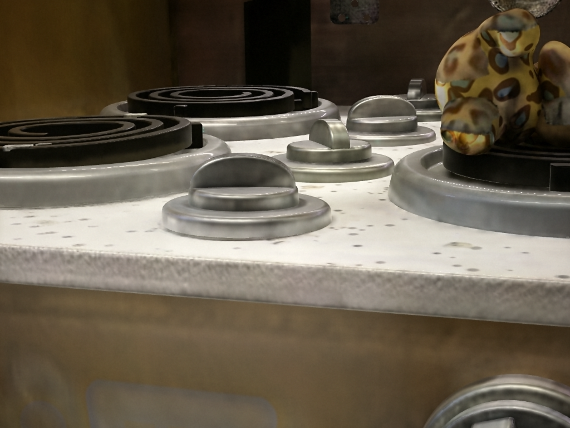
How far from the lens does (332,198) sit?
35.7 centimetres

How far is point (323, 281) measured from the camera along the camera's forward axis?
0.27 meters

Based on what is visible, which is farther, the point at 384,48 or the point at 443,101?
the point at 384,48

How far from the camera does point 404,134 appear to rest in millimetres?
481

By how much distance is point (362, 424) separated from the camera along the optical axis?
0.28 metres

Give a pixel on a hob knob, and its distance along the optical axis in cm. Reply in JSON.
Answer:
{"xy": [216, 191], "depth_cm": 31.1}

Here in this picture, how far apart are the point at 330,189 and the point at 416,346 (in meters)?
0.12

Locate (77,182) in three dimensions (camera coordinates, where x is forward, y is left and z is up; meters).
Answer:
(0.351, 0.072, 0.011)

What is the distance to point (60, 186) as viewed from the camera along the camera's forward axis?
1.148ft

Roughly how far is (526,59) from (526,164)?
35 mm

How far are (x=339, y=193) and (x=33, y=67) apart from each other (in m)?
0.23

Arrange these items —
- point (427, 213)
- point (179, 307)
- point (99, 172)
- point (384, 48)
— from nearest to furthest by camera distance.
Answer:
point (179, 307) → point (427, 213) → point (99, 172) → point (384, 48)

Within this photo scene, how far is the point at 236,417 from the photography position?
0.954ft

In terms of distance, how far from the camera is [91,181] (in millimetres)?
352

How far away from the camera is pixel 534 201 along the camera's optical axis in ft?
0.97

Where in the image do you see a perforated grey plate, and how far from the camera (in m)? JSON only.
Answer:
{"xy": [337, 10], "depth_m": 0.574}

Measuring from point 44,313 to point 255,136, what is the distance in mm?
221

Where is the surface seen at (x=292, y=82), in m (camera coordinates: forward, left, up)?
(0.662, -0.005, 0.086)

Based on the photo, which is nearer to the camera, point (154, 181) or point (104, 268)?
point (104, 268)
